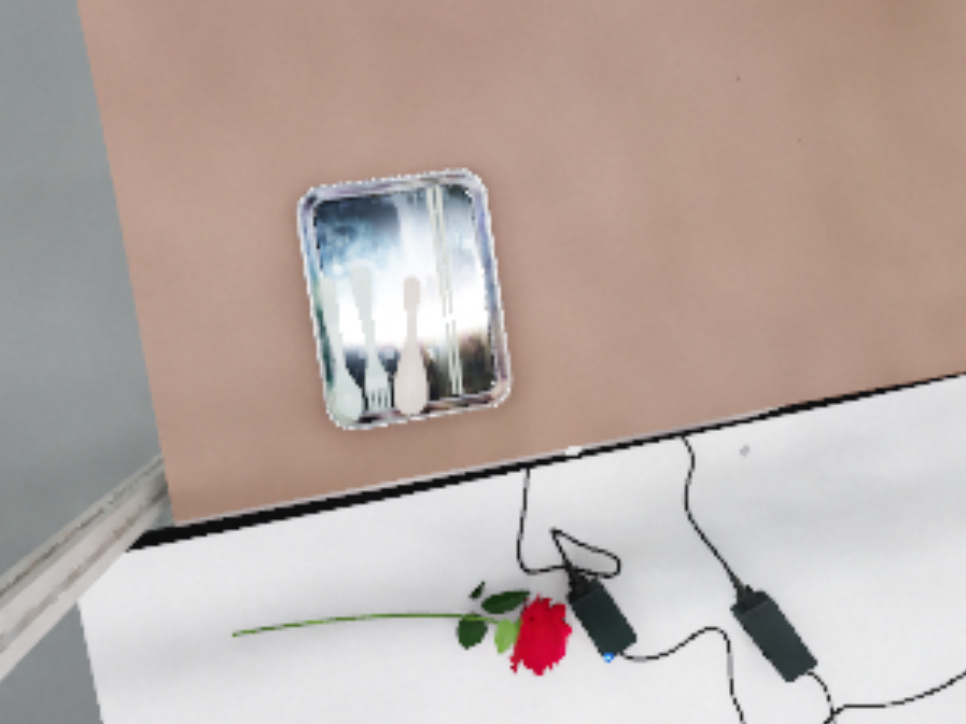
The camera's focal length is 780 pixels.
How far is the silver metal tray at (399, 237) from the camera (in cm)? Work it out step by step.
Real size: about 25.7 cm
Opposite edges: (387, 178), (422, 419)
Apparent size = sqrt((422 - 387)^2 + (419 - 178)^2) = 244 px
Depth = focal length * real size / apparent size = 780 * 25.7 / 244 = 82.2 cm
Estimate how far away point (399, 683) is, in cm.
85.9
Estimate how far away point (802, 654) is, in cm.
89.2
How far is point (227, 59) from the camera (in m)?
0.80
